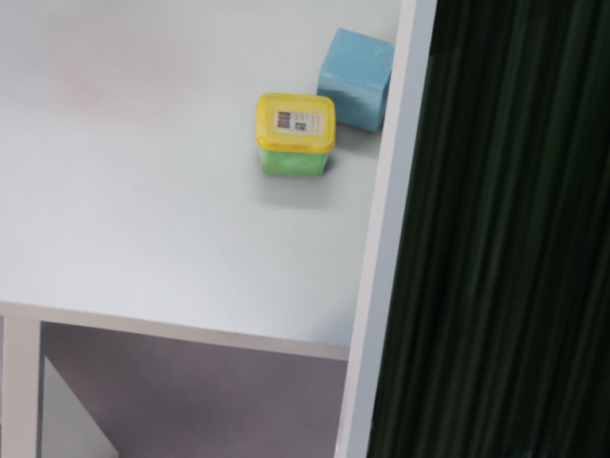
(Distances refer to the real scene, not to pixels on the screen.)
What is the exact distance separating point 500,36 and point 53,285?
0.72 metres

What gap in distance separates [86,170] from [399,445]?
477 millimetres

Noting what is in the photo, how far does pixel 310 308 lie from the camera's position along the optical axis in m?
3.28

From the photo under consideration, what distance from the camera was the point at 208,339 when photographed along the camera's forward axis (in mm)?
3264

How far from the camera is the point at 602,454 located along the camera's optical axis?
3.39m

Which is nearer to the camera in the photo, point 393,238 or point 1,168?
point 393,238

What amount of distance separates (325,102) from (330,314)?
245 millimetres

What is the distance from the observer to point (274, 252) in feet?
10.90

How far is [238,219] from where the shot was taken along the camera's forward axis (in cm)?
334.6

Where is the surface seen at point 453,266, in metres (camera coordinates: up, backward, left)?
(-0.035, -2.955, -0.136)

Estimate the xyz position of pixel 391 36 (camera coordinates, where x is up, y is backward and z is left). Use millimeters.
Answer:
(210, -3532, -94)

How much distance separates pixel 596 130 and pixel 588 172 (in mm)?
62

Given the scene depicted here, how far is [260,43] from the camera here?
11.515 feet

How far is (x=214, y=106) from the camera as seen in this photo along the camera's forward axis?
3445 millimetres

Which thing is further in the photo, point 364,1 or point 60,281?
point 364,1

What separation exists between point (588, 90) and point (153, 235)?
2.067 ft

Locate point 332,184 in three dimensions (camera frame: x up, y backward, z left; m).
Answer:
(0.046, -3.387, -0.029)

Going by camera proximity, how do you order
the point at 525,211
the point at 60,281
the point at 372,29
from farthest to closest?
the point at 372,29 > the point at 60,281 > the point at 525,211

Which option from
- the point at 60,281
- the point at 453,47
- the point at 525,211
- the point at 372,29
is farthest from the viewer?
the point at 372,29

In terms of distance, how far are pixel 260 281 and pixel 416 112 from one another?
0.59m

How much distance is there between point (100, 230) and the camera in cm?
332.0

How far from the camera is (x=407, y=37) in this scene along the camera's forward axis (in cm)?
265.9
